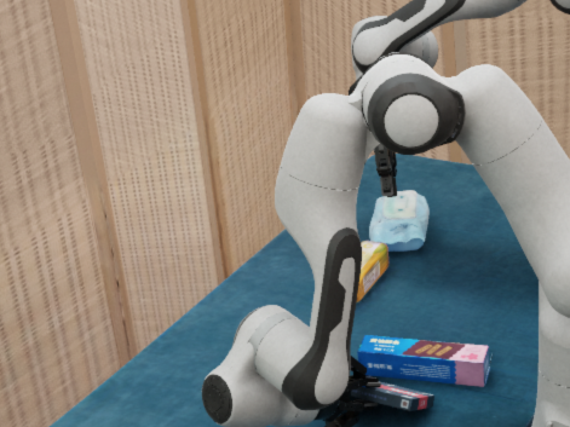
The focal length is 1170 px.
Which is the closer of the two, the spot at [304, 6] or the pale blue wipe pack at [401, 234]? The pale blue wipe pack at [401, 234]
Estimate how far from the lens the spot at [65, 98] is. 240 cm
hey which is further back, the spot at [58, 260] or the spot at [466, 315] The spot at [58, 260]
Let me know the depth of the spot at [15, 252]. 245 cm
Give me the range from the camera to the spot at [205, 300]. 229 cm
please estimate depth for the spot at [500, 321] 212 cm
